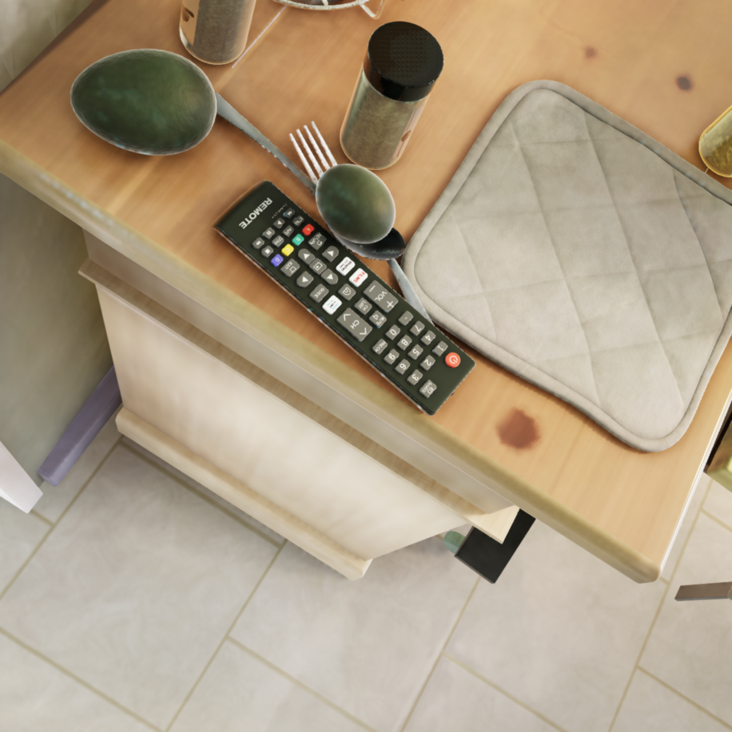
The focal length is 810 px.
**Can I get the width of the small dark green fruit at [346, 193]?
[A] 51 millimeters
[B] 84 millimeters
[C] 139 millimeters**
[A] 51 millimeters

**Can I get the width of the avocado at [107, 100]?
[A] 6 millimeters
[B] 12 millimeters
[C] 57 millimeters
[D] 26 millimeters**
[C] 57 millimeters

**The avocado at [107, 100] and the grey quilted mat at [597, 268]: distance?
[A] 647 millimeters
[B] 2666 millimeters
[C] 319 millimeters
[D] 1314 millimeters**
[C] 319 millimeters

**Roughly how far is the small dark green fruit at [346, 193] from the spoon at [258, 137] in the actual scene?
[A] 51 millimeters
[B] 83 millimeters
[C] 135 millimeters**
[B] 83 millimeters

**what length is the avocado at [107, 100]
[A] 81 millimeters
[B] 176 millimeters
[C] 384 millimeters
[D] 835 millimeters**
[A] 81 millimeters

